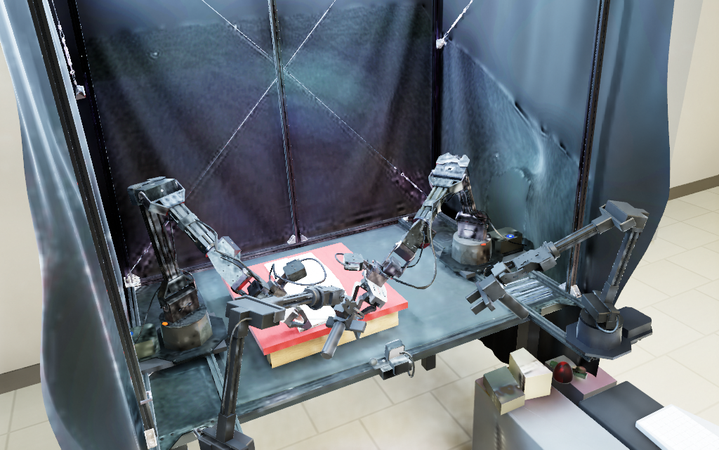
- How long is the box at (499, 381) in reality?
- 0.13m
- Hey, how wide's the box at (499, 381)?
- 0.09m
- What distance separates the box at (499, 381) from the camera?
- 1.61m
